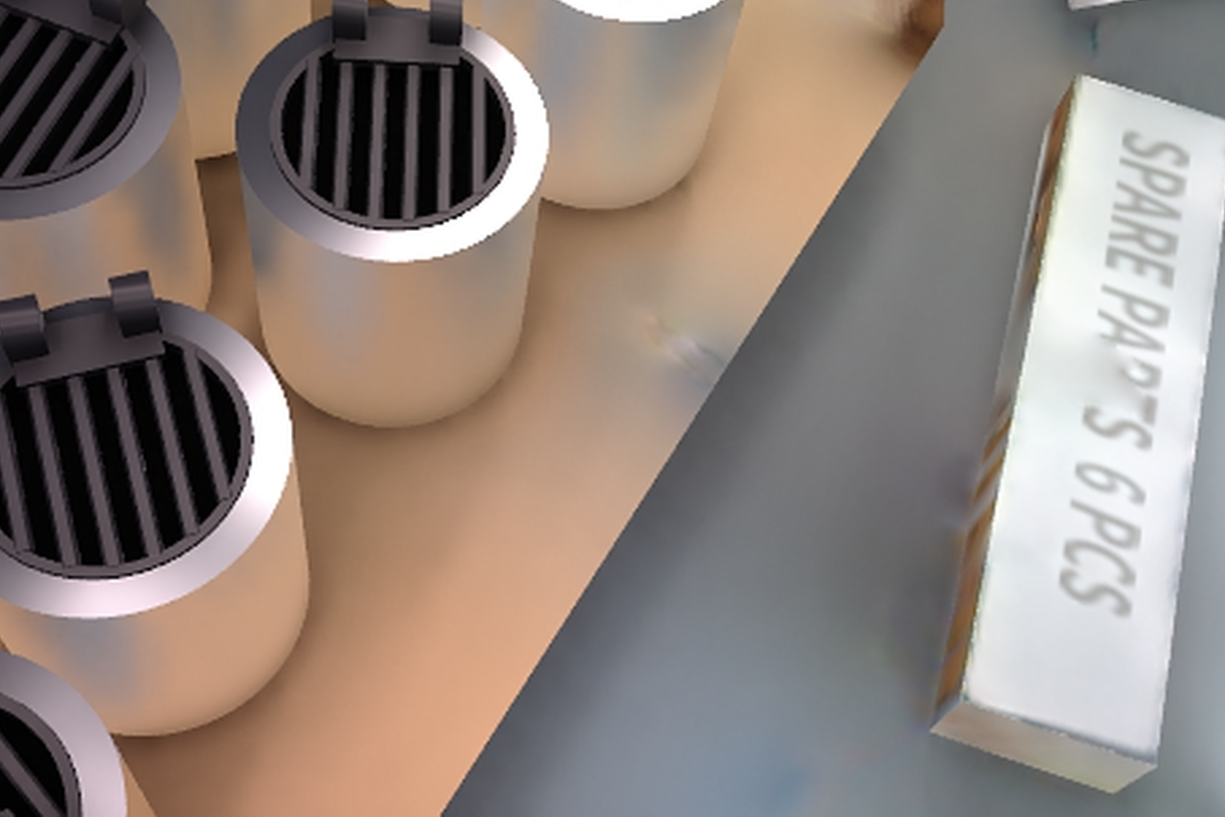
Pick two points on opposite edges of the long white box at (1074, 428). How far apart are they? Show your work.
Physical span ≈ 7.8 cm
Opposite edges: (990, 412), (1194, 452)
Span in the image = √((1194 - 990)² + (452 - 412)²) = 208 px
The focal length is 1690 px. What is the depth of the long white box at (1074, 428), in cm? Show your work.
Depth = focal length × physical span / span in the image = 1690 × 7.8 / 208 = 63.4 cm
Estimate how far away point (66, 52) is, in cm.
45.5
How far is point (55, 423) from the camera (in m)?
0.408
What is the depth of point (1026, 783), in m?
0.596
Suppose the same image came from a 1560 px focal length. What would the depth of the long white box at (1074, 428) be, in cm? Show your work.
Depth = focal length × physical span / span in the image = 1560 × 7.8 / 208 = 58.5 cm
